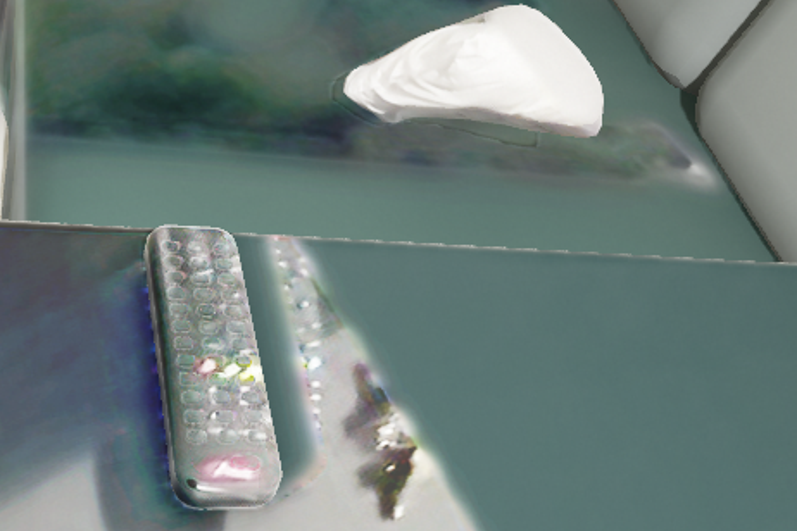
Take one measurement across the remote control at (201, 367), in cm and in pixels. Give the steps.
Physical size ≈ 4.6 cm
Opposite edges: (158, 373), (260, 360)
Size in pixels = √((260 - 158)² + (373 - 360)²) = 103 px
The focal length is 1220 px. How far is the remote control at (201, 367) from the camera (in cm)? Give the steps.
Distance = focal length · physical size / size in pixels = 1220 · 4.6 / 103 = 54.5 cm
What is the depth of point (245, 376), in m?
0.54
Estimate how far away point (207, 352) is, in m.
0.55
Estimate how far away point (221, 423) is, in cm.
52.3
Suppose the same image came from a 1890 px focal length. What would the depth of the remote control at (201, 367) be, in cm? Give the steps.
Distance = focal length · physical size / size in pixels = 1890 · 4.6 / 103 = 84.4 cm
